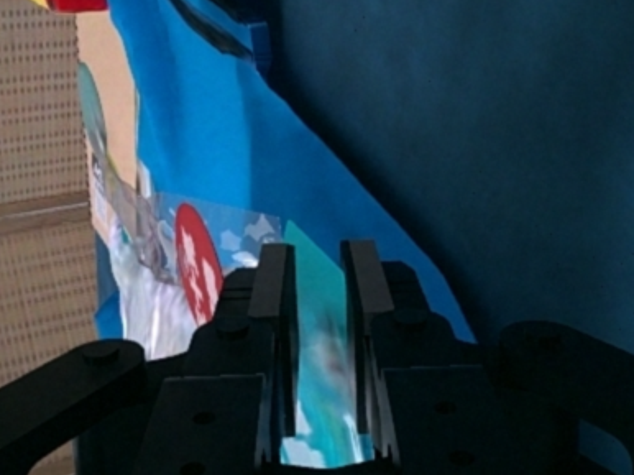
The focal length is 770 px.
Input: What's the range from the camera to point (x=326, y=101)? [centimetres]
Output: around 29.1 cm
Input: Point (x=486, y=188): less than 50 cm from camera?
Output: yep
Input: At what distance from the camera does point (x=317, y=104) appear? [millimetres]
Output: around 297 mm
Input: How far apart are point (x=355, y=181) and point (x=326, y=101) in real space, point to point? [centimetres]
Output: around 4.1 cm
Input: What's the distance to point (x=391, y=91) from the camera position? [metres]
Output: around 0.253 m
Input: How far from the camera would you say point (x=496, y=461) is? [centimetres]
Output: around 7.7 cm
